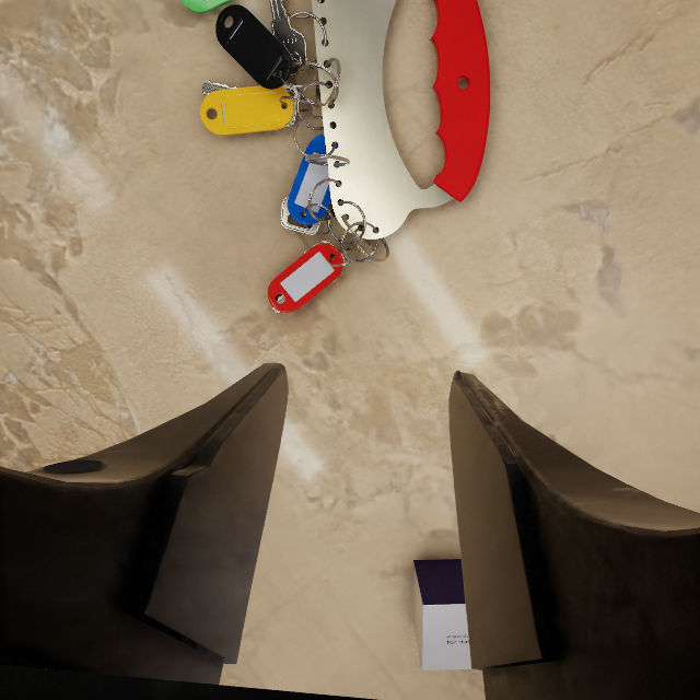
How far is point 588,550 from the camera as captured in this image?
62mm

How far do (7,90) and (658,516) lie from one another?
0.35 metres

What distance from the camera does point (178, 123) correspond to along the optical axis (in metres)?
0.30

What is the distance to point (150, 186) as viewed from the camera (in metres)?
0.30

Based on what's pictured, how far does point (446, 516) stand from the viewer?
1.166ft

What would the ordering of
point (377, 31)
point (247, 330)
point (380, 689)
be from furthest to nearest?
point (380, 689) → point (247, 330) → point (377, 31)

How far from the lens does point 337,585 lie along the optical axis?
1.201ft

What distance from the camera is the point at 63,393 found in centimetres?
33.0

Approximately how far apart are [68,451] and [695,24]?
0.42m

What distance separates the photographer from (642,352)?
332 mm

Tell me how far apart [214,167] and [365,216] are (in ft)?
0.28

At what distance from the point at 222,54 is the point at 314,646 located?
0.37 m

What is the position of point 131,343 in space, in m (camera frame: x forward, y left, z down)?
(0.324, 0.128, -0.004)

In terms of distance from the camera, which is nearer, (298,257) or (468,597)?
(468,597)

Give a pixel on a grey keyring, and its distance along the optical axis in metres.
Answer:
(364, 123), 0.291 metres

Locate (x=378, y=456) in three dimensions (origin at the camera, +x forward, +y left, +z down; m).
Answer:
(0.344, -0.018, 0.066)

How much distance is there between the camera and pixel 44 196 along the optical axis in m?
0.30
